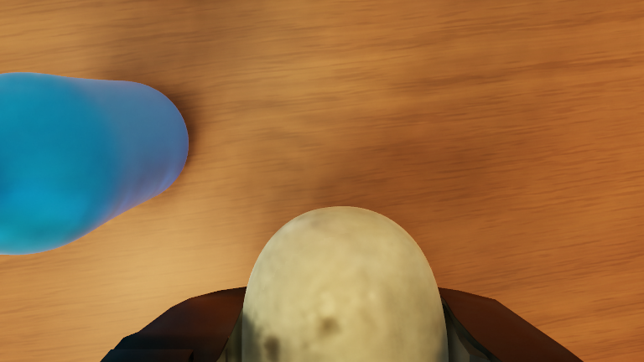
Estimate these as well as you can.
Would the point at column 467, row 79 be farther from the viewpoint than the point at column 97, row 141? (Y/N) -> Y
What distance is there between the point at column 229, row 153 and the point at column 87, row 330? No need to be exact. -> 7 cm
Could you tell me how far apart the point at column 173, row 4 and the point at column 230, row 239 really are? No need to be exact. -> 7 cm
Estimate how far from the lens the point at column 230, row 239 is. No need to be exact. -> 17 cm
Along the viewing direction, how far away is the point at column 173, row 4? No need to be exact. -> 16 cm
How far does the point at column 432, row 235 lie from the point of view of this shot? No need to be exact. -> 17 cm
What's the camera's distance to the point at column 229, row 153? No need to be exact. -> 16 cm
